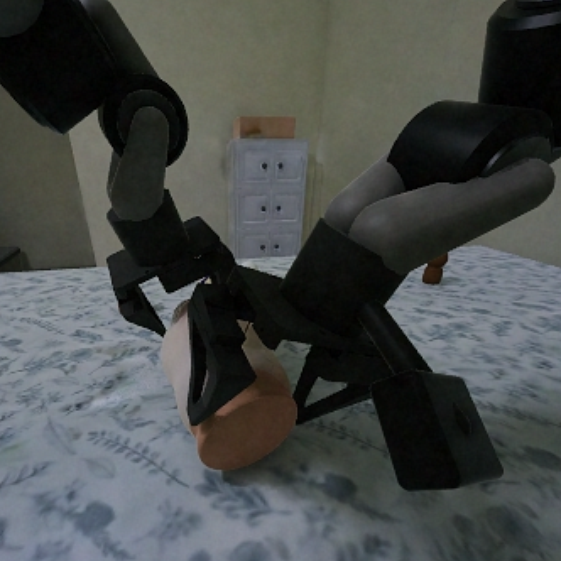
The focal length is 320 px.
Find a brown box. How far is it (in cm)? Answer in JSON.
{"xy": [261, 130], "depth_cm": 151.0}
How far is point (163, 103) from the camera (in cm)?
21.3
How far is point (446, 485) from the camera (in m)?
0.107
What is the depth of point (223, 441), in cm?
22.1
